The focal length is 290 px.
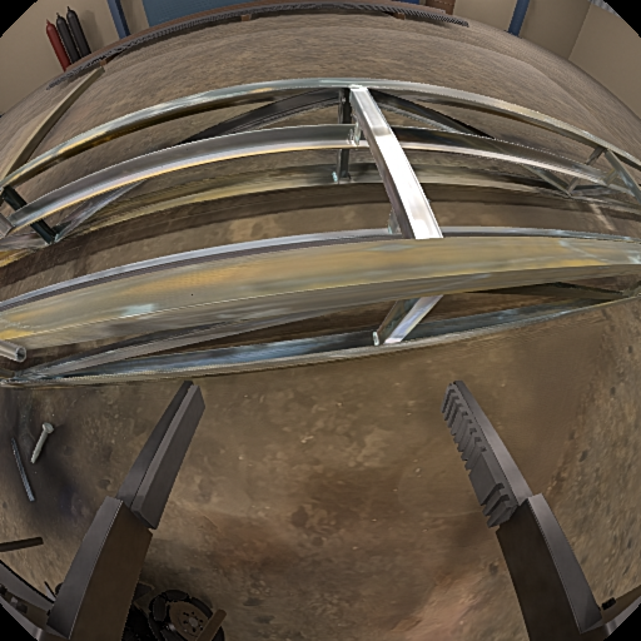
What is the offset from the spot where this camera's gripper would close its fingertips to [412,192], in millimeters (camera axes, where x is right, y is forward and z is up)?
(121, 249, 199)

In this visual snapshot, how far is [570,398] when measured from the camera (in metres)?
0.583

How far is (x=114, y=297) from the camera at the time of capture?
0.281 m

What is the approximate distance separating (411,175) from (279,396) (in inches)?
19.09

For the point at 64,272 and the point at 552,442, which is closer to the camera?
the point at 552,442

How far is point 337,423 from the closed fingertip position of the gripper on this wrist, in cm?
51.5

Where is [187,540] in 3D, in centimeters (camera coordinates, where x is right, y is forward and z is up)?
(-29.2, 47.3, -48.2)

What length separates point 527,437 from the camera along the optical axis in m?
0.554

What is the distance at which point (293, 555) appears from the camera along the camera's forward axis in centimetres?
47.2

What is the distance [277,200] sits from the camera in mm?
819

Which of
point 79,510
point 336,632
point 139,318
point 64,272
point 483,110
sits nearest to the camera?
point 139,318

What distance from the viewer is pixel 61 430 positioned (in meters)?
0.548

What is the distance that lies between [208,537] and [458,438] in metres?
0.646

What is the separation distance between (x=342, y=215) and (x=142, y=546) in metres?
0.830

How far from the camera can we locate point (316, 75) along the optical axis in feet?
4.032

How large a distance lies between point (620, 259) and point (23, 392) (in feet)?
5.125

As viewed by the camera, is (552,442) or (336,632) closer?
(336,632)

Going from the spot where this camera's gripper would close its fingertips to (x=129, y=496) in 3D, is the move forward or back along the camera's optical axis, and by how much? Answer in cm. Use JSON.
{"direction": "back", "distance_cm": 4.8}

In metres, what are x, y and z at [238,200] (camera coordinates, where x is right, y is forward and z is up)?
(-0.249, 0.823, 0.364)

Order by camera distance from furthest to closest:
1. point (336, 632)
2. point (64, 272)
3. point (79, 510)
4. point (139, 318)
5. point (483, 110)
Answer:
point (64, 272), point (483, 110), point (79, 510), point (336, 632), point (139, 318)

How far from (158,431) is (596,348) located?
3.527ft

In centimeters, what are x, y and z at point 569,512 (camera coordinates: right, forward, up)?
(65.9, 46.1, -51.0)

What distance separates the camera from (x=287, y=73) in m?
1.254

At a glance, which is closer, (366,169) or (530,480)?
(530,480)

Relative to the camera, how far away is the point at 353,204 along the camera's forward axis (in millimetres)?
812

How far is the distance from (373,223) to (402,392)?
0.463 metres

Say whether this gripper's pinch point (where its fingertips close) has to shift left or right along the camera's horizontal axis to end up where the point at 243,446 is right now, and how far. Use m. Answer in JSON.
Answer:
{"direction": "left", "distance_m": 0.162}
